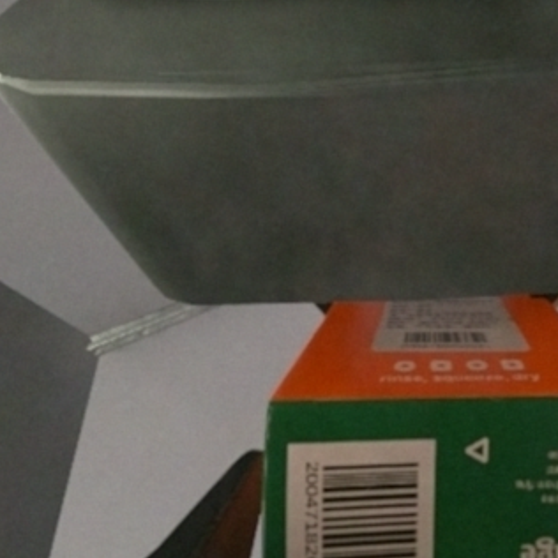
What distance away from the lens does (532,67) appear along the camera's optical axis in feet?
0.050

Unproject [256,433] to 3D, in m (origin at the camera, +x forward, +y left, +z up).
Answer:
(0.696, 0.003, -0.190)

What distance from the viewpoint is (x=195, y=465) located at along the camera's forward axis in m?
0.719

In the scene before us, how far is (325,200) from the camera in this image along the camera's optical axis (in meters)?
0.025

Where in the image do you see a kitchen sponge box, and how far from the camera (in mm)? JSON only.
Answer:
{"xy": [509, 449], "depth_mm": 75}

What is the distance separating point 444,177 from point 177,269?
0.021 metres

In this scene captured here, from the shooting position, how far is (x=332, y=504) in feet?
0.287

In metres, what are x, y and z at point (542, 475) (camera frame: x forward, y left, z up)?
(0.075, -0.049, -0.035)

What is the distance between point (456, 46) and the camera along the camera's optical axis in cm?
1.7

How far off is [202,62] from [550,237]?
0.081 feet

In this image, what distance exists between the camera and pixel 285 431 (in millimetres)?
86

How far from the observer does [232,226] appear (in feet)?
0.097

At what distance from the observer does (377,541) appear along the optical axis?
87 millimetres

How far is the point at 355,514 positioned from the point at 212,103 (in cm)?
8.4
